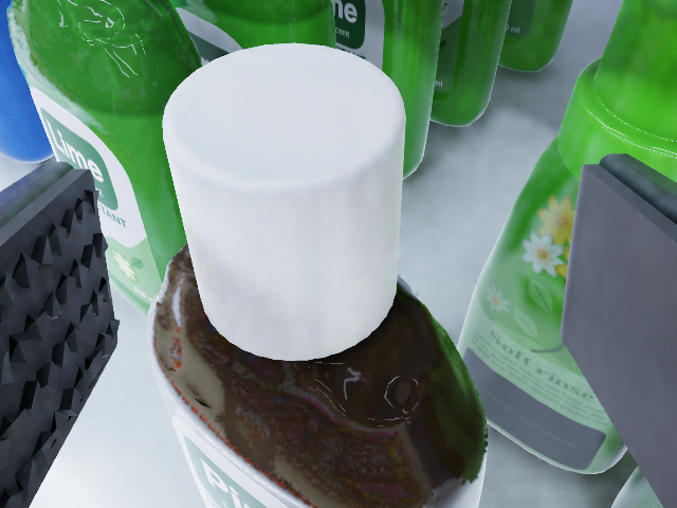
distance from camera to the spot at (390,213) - 8.8 cm
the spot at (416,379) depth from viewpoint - 10.2 cm
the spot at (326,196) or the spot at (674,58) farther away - The spot at (674,58)
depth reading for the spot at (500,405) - 23.1 cm
